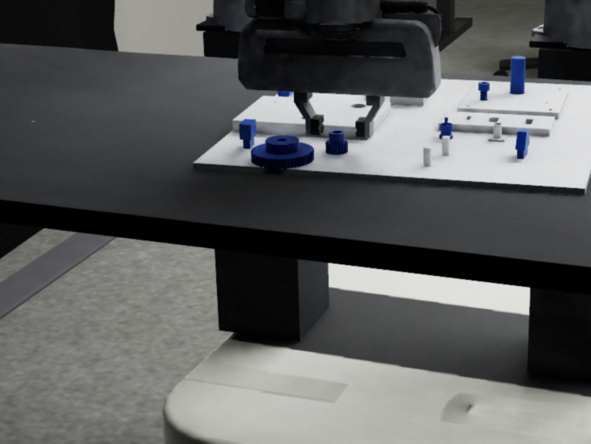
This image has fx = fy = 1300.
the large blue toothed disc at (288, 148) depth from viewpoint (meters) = 1.27
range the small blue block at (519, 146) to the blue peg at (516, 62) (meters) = 0.22
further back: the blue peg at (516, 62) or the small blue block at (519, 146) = blue peg
